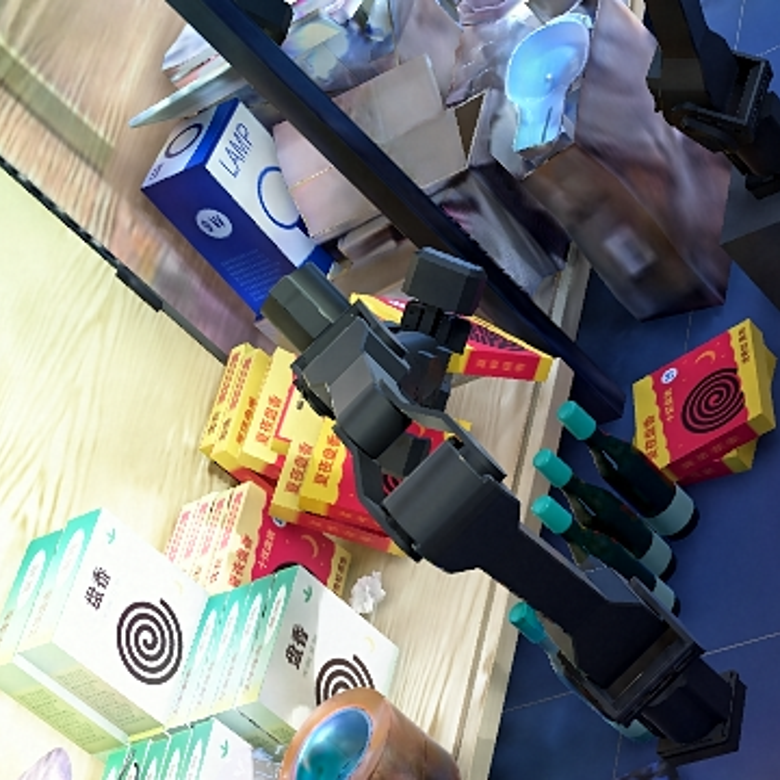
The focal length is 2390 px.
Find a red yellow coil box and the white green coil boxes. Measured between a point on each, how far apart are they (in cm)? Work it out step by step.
Red yellow coil box: at (733, 369), depth ≈ 220.9 cm
White green coil boxes: at (92, 596), depth ≈ 202.3 cm
Offset in the image plane ≈ 58.8 cm
Depth offset = 220.9 - 202.3 = 18.6 cm
Straight-line distance = sqrt(offset in the image plane^2 + depth offset^2) = sqrt(58.8^2 + 18.6^2) = 61.7 cm
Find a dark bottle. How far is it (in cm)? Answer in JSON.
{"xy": [633, 466], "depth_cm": 212.1}
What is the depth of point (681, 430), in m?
2.202
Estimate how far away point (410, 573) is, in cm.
221.8
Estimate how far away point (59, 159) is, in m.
2.293
